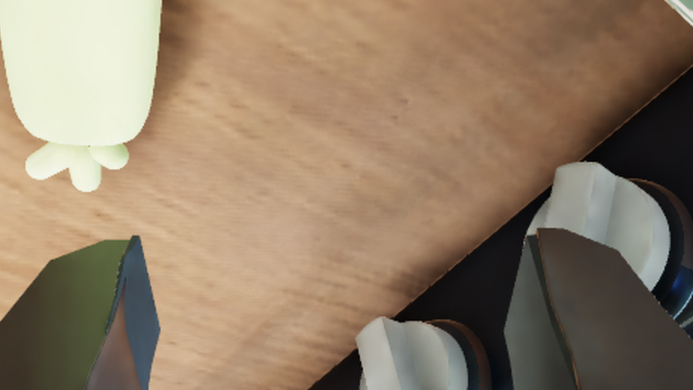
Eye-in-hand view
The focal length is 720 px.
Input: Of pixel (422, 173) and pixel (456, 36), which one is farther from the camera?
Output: pixel (422, 173)
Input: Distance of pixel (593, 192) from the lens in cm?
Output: 12.5 cm
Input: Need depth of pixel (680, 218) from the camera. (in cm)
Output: 12.4 cm
